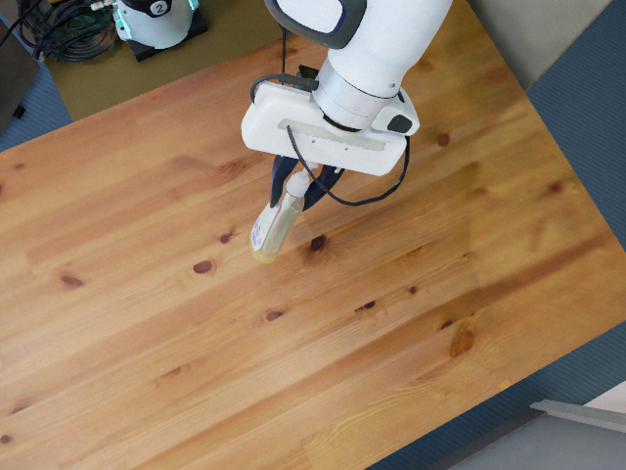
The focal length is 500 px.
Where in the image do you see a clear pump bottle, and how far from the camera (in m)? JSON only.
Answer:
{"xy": [278, 225], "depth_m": 0.688}

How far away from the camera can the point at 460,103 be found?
3.094 ft

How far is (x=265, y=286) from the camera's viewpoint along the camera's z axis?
2.772 feet

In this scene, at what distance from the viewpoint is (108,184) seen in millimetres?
869

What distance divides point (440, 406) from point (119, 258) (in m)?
0.583

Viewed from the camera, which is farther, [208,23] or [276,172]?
[208,23]

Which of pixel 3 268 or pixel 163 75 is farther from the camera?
pixel 163 75

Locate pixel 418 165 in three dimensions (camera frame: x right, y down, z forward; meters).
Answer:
(0.190, -0.125, 0.910)

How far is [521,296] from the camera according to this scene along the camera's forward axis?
866mm

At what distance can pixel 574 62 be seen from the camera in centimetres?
183.2

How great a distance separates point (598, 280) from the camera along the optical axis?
2.889ft

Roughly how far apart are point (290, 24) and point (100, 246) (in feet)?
1.755

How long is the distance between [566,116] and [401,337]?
4.403 ft

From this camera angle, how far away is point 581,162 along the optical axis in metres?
1.744

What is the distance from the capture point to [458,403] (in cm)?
82.0

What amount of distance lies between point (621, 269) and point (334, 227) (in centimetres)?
51.4

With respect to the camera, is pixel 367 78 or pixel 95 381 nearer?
pixel 367 78

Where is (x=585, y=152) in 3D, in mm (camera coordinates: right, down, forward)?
(950, -288, 1753)
